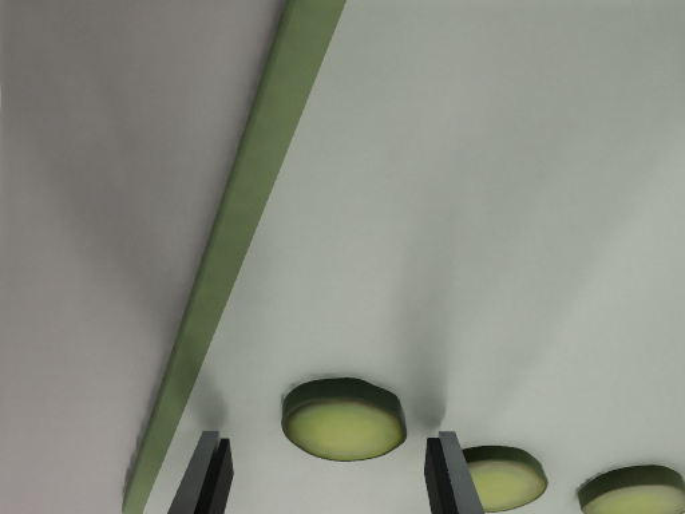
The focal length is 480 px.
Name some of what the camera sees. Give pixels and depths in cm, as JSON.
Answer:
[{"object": "green cucumber slice", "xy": [331, 414], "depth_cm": 11.7}]

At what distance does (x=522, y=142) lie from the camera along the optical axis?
0.253ft

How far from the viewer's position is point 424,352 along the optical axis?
110 mm

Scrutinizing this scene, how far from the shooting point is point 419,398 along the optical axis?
0.397 feet

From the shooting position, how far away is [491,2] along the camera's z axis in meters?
0.064

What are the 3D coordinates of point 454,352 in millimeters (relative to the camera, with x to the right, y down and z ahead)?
(25, 22, 110)

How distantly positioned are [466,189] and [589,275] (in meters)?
0.033

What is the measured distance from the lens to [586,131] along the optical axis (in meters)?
0.076

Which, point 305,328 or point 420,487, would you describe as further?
point 420,487

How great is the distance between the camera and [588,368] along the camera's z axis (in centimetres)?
11.3

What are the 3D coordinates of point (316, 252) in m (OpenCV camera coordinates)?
(-0.005, -0.001, 0.091)

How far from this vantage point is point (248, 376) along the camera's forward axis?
11.6 cm

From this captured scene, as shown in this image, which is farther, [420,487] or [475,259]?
[420,487]

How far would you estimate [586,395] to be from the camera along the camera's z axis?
120 millimetres

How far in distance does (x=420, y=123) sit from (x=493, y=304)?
0.143 feet

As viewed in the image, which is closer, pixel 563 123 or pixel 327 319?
pixel 563 123

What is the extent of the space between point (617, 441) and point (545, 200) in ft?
0.289

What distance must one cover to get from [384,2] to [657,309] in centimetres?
8.3
